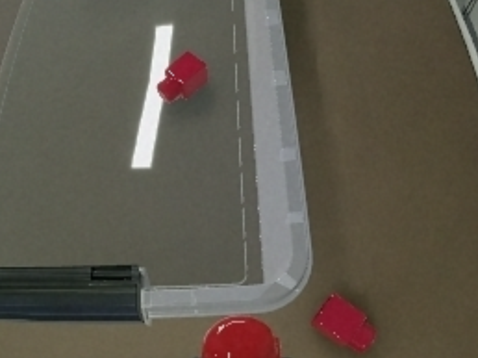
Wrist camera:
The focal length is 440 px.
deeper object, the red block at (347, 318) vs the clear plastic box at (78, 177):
The clear plastic box.
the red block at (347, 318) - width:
0.034m.
